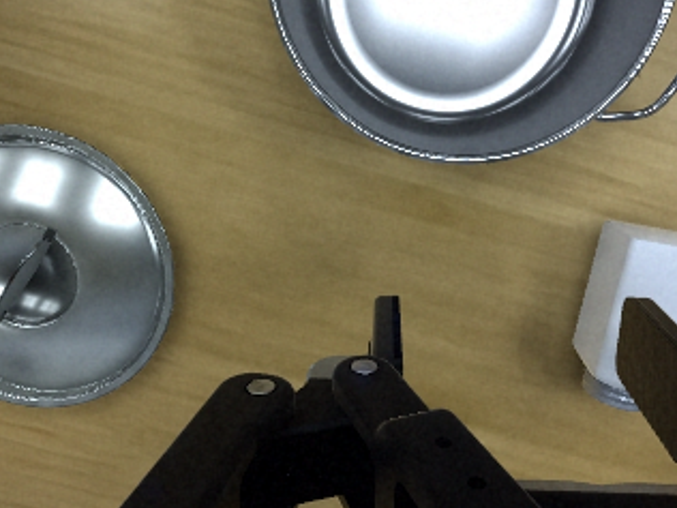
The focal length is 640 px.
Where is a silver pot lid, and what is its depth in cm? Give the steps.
Position in the image: (63, 230)
Endpoints: (29, 124), (29, 406)
Span in the image = 406 - 124 = 282 px
Physical span ~ 12.2 cm
Depth = focal length * physical span / span in the image = 640 * 12.2 / 282 = 27.7 cm
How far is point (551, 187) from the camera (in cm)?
25.6
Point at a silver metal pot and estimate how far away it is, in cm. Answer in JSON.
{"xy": [455, 16], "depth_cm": 24.1}
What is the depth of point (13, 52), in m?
0.253
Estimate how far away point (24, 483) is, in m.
0.296
